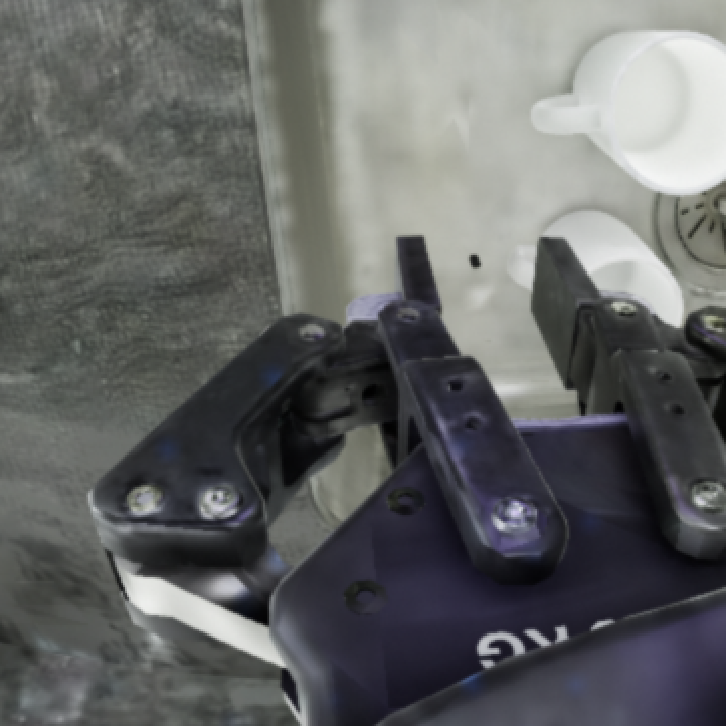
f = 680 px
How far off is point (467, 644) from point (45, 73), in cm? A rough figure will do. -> Close to 26 centimeters.
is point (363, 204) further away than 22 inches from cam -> No
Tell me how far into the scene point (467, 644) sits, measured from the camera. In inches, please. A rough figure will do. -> Roughly 3 inches.
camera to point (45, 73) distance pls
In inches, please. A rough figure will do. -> Point (45, 73) sits about 9 inches away.
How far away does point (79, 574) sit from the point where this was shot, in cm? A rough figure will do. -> 37 centimeters, roughly.
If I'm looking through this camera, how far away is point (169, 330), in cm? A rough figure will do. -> Depth: 28 centimeters.
